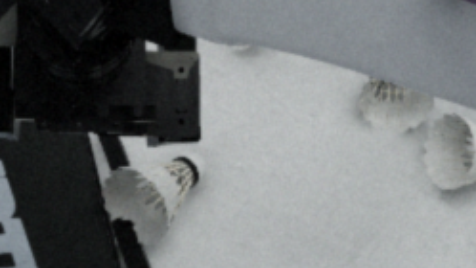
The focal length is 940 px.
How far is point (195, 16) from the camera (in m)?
0.355
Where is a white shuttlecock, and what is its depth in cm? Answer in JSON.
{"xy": [153, 221], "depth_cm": 73.4}
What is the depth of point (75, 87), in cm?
50.0
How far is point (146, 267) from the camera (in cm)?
70.4
